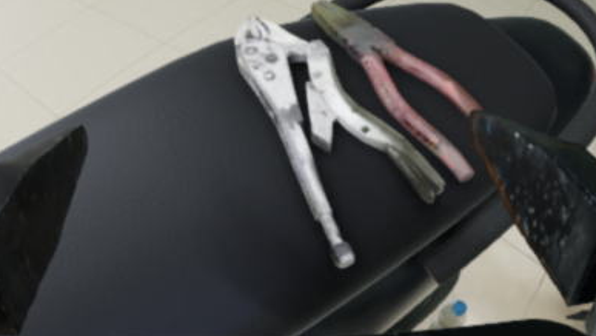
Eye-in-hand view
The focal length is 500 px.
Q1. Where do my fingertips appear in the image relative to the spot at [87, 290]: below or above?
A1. above

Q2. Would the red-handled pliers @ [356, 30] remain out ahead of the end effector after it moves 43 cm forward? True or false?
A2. false

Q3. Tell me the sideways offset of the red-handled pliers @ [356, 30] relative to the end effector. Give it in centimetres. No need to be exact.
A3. right: 8

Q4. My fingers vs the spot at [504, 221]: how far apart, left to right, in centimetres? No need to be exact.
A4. right: 18

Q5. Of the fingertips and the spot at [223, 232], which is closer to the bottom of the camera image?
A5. the spot at [223, 232]

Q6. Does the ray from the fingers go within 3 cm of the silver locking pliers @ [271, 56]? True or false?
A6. false

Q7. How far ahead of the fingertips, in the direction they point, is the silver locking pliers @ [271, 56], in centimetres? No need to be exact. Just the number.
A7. 23

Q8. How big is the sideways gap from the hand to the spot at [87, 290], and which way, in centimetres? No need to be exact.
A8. left: 11

